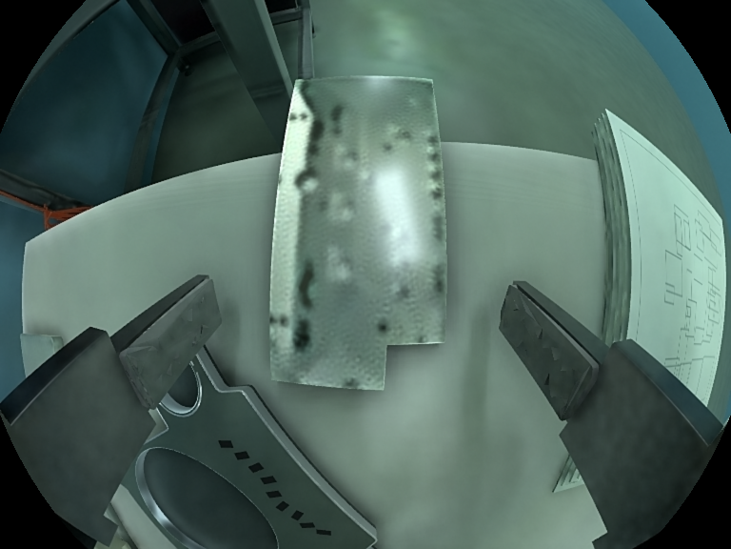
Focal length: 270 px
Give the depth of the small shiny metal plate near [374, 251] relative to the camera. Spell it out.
Nine centimetres
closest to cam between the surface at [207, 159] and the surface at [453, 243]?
The surface at [453, 243]
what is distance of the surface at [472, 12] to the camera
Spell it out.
Ninety-five centimetres
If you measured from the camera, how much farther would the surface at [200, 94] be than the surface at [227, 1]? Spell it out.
Seventy-four centimetres
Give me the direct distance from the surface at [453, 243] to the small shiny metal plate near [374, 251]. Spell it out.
Three centimetres
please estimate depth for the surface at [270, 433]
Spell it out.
Eight centimetres
